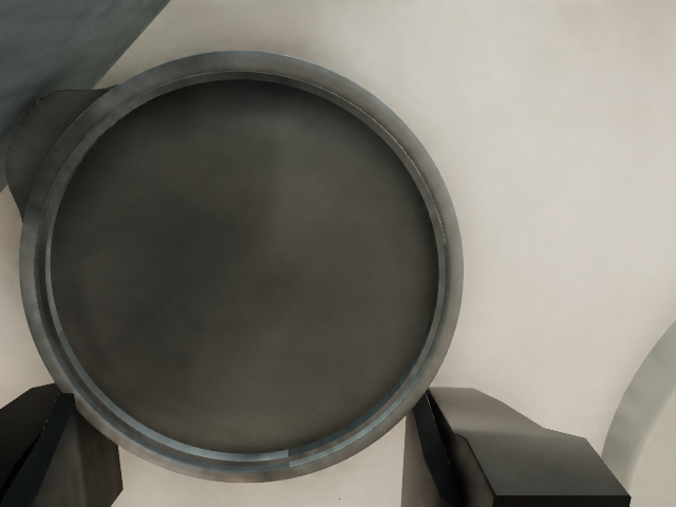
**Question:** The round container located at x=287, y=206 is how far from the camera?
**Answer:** 3.6 inches

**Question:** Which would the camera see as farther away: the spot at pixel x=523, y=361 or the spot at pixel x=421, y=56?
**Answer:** the spot at pixel x=523, y=361

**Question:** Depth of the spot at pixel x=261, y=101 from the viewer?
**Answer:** 3.4 inches

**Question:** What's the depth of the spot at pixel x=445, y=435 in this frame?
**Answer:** 3.7 inches

